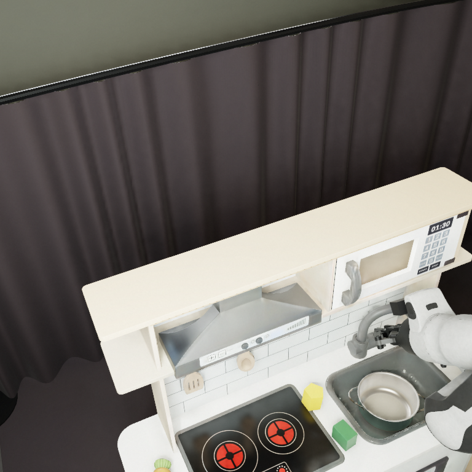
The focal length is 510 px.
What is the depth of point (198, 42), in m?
1.958
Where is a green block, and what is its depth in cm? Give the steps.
Pixel: (349, 434)
Edges: (334, 424), (354, 445)
Span in pixels = sqrt((354 - 334)^2 + (445 - 424)^2) = 29 px
True span: about 5.4 cm
Distance = focal length * true span / span in pixels = 510 * 5.4 / 29 = 95.0 cm
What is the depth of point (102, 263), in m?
1.692
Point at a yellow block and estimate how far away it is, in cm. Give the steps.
Pixel: (308, 396)
Edges: (309, 410), (315, 384)
Span in pixels = sqrt((315 - 309)^2 + (410 - 384)^2) = 27 px
True span: about 5.3 cm
Distance = focal length * true span / span in pixels = 510 * 5.3 / 27 = 100.1 cm
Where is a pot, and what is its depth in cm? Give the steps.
Pixel: (397, 399)
Edges: (366, 420), (406, 380)
Span in pixels = sqrt((406 - 366)^2 + (420 - 380)^2) = 57 px
True span: about 12.5 cm
Distance = focal length * true span / span in pixels = 510 * 12.5 / 57 = 111.8 cm
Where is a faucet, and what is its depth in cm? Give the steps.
Pixel: (355, 352)
Edges: (350, 355), (370, 334)
Span in pixels = sqrt((370 - 350)^2 + (355 - 334)^2) = 29 px
True span: about 6.4 cm
Distance = focal length * true span / span in pixels = 510 * 6.4 / 29 = 112.6 cm
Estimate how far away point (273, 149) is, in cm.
176.6
